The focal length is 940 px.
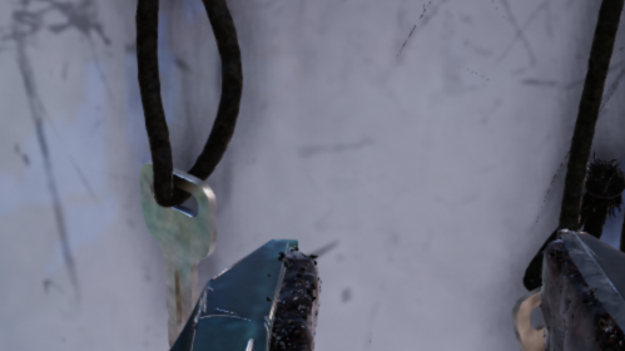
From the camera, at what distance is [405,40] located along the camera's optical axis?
19.1 cm

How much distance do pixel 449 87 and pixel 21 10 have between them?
0.295 feet

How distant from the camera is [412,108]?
19.7cm

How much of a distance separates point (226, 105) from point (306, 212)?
1.58 inches

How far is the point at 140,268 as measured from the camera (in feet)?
0.725

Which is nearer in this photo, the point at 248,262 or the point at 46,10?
the point at 248,262

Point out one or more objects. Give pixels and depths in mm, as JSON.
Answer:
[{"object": "key", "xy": [179, 231], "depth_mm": 192}]

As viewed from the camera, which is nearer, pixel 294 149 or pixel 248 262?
pixel 248 262

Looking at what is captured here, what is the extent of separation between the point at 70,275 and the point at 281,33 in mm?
80

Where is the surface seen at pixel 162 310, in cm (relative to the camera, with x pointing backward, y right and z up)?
(-22.6, -3.6, -3.2)

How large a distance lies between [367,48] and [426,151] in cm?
2.6

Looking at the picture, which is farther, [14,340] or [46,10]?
[14,340]

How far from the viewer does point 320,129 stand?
0.201 metres

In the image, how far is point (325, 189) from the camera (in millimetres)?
208

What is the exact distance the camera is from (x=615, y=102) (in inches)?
7.60

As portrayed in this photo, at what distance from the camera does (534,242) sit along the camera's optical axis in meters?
0.209

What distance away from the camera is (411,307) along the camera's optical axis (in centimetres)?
22.0

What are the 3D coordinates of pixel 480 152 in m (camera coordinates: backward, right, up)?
(-0.201, 0.036, 0.005)
